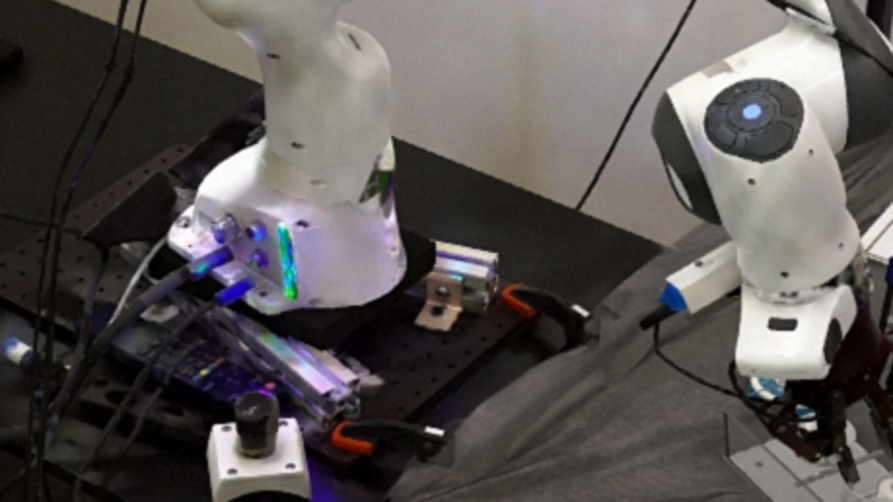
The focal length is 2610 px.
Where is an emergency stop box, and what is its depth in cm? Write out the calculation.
Pixel: (267, 450)
Endpoints: (208, 468), (305, 456)
Size in pixels = √((305 - 208)² + (468 - 456)²) = 98 px
Real size ≈ 8.2 cm
Depth = focal length · real size / size in pixels = 2610 · 8.2 / 98 = 218.4 cm
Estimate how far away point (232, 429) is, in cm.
220.3
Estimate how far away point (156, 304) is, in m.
2.427
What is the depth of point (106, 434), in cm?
225.7
